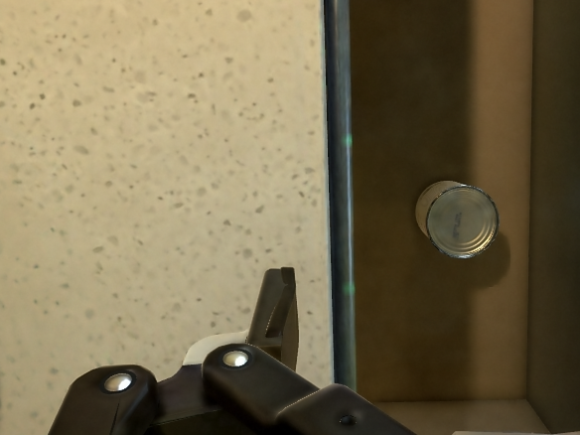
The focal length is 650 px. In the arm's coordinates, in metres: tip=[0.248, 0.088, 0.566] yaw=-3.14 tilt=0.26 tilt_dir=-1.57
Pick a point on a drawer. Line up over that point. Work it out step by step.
Drawer: pixel (342, 192)
Where the gripper would land: (370, 175)
Offset right in the image ≈ -0.033 m
Offset up in the image ≈ 0.009 m (measured parallel to the ground, though from here the point appears below the landing spot)
Image right, in the arm's axes = (cos(yaw), sin(yaw)) = (cos(-3.14), sin(-3.14)) = (-1.000, -0.002)
Image up, in the arm's axes = (-sin(yaw), cos(yaw)) = (0.002, -1.000)
Move = offset right × image right + offset up × image up = -0.033 × (-1.000, -0.002) + 0.009 × (0.002, -1.000) = (0.033, -0.009) m
Goal = tip + move = (0.248, 0.088) + (0.033, -0.009) = (0.281, 0.079) m
Length of the move = √(0.033² + (-0.009)²) = 0.034 m
Lined up before moving (within 0.02 m)? 0.034 ≥ 0.02, so no
